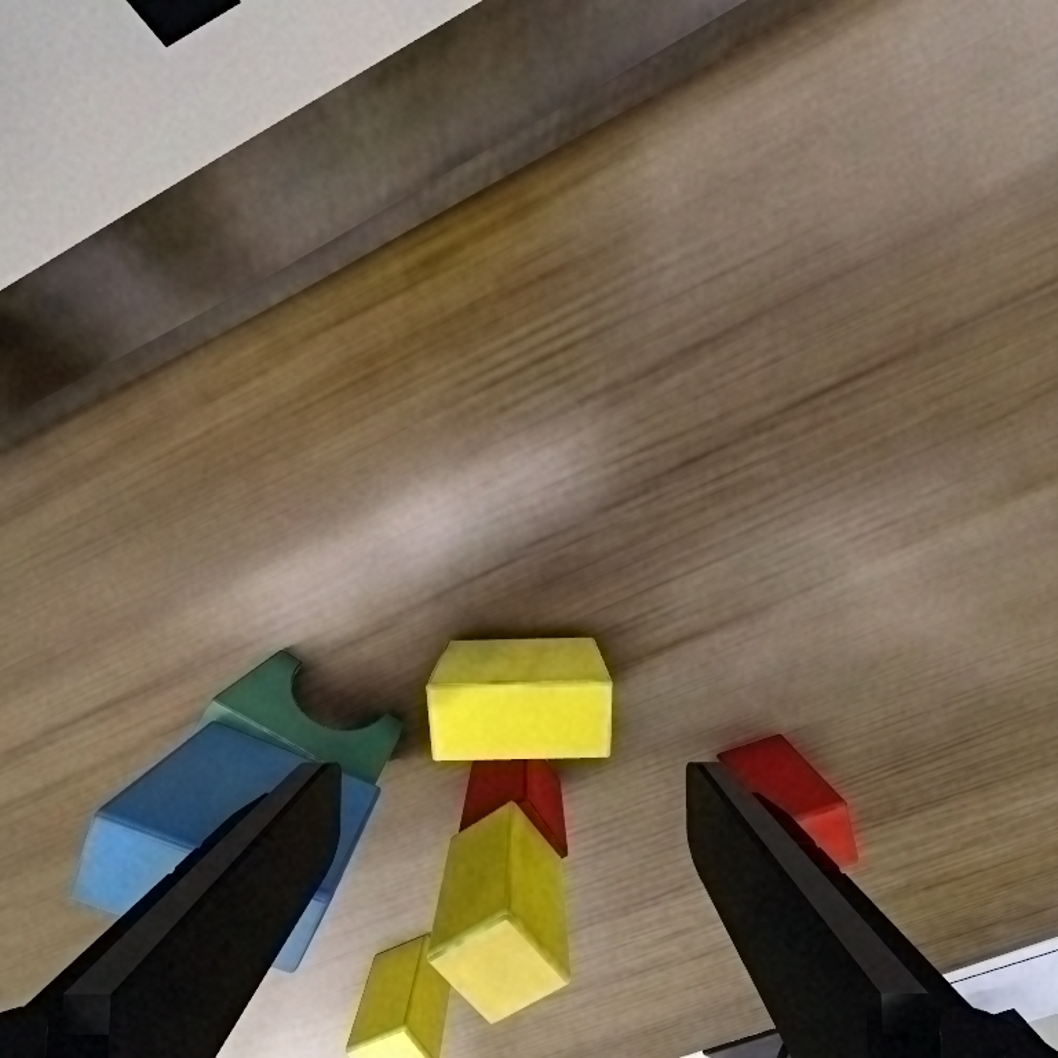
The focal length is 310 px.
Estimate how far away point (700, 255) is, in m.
0.107
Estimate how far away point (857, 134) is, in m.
0.101
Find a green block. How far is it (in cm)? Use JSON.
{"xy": [256, 701], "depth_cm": 10.9}
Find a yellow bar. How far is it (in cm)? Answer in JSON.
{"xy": [528, 715], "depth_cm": 10.3}
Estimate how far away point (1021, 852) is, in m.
0.151
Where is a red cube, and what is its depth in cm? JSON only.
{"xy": [502, 785], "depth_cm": 11.9}
